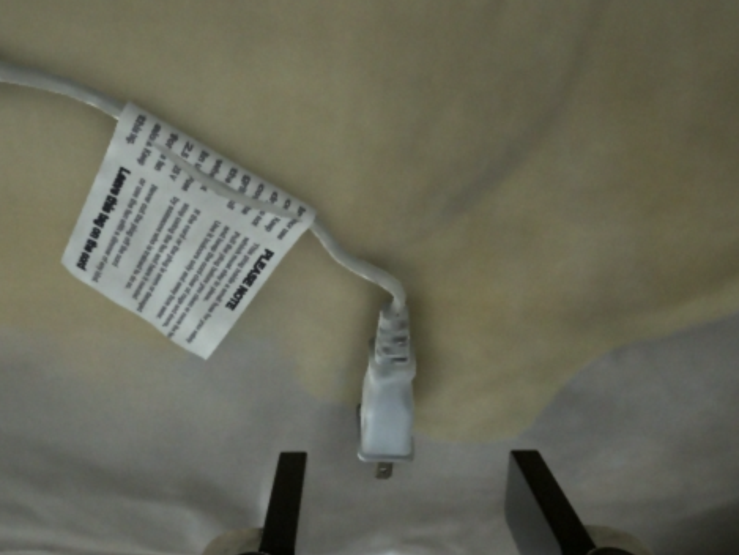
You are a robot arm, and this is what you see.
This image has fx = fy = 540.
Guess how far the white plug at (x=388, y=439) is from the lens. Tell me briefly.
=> 17.4 cm from the camera.
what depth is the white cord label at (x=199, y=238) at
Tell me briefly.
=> Around 14.2 cm.
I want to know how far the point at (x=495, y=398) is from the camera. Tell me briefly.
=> 19.3 cm.
